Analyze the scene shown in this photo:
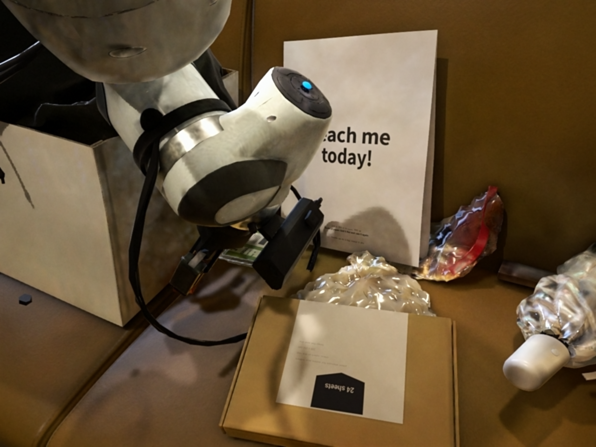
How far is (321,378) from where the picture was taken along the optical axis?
51.5 centimetres

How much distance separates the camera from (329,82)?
2.249 ft

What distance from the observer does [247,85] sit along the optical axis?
2.633ft

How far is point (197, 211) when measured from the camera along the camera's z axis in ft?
1.38

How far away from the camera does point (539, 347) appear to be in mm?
495

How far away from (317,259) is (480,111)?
303 mm

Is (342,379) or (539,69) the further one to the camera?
(539,69)

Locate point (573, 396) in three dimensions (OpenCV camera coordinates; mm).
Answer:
(302, 190, 539)

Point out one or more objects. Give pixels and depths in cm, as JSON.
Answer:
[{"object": "flat brown cardboard box", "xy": [316, 349], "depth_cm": 53.9}]

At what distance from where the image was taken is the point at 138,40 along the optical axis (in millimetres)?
209

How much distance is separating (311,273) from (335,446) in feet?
0.90

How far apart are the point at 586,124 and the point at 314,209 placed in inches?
13.48

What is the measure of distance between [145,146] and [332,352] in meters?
0.29

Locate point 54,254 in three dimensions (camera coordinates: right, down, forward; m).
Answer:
(-0.316, 0.040, 0.637)

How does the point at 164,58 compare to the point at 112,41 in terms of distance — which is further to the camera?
the point at 164,58

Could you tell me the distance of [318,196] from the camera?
2.393 feet

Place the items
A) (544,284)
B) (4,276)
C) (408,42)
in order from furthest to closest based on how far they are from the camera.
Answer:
1. (4,276)
2. (408,42)
3. (544,284)

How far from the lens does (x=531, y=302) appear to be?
56.2cm
